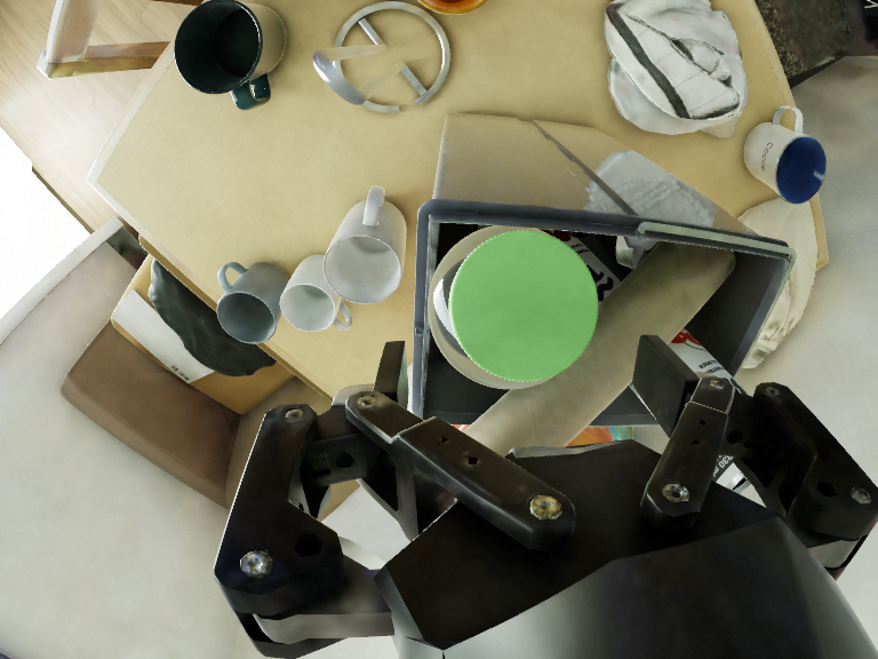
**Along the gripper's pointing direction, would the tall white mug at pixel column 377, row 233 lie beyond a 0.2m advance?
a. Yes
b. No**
a

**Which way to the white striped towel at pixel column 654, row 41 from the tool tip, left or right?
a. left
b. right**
b

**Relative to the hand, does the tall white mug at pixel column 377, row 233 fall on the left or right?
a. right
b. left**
b

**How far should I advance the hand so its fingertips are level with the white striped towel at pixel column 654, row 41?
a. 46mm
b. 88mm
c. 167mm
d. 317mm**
d

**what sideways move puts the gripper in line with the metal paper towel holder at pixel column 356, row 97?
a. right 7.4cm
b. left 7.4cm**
b

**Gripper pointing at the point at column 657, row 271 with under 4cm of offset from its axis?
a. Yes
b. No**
b

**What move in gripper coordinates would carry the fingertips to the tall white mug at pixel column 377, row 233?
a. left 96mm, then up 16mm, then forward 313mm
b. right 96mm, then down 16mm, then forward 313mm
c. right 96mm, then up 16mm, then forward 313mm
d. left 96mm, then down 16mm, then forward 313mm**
d

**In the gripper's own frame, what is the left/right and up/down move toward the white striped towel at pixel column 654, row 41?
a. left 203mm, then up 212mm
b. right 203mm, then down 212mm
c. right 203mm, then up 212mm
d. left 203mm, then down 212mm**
c

